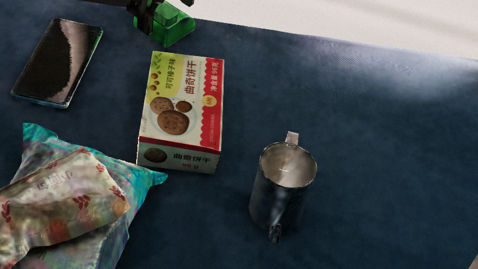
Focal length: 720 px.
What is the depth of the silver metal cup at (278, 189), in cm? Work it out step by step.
Actual size ≈ 11.1 cm
Edge pixels: (264, 230), (298, 138)
Apparent size = √((298 - 264)² + (230 - 138)²) = 98 px
Depth = focal length × actual size / apparent size = 720 × 11.1 / 98 = 81.6 cm
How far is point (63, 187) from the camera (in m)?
0.720
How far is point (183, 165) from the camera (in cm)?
86.8
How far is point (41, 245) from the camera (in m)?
0.691
